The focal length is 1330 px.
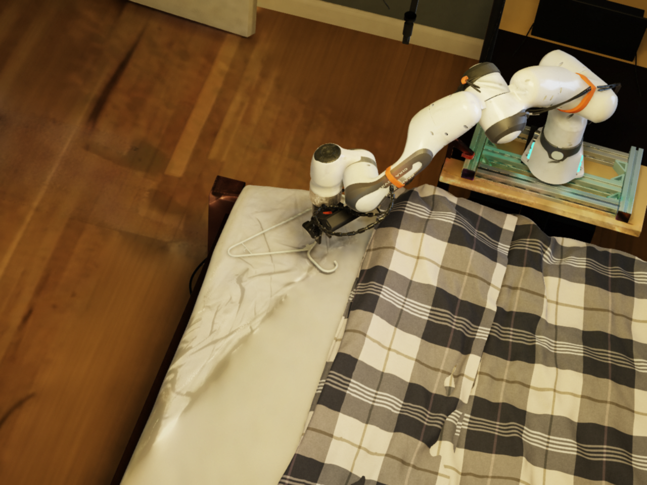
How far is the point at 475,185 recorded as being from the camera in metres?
3.929

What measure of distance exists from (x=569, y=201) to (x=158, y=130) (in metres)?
1.713

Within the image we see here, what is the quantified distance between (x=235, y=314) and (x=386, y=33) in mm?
2011

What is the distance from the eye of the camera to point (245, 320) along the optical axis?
367.7cm

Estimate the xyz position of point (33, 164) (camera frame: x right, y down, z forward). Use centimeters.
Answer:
(-104.1, -28.0, 478.7)

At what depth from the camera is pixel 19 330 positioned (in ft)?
14.244

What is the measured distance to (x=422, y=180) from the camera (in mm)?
4892

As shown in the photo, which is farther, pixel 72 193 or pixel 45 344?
pixel 72 193

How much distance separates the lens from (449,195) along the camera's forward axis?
3912 mm

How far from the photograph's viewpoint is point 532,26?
436.9 cm

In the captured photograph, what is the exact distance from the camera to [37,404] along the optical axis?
4.175 metres

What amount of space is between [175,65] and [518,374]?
2157 millimetres

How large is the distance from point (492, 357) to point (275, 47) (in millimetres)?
2045

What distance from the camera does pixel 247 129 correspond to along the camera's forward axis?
497.9 cm

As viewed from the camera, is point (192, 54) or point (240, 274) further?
point (192, 54)

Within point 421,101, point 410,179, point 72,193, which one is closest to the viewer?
point 410,179

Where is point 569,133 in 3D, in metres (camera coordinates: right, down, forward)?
(0.690, -0.305, 3.734)
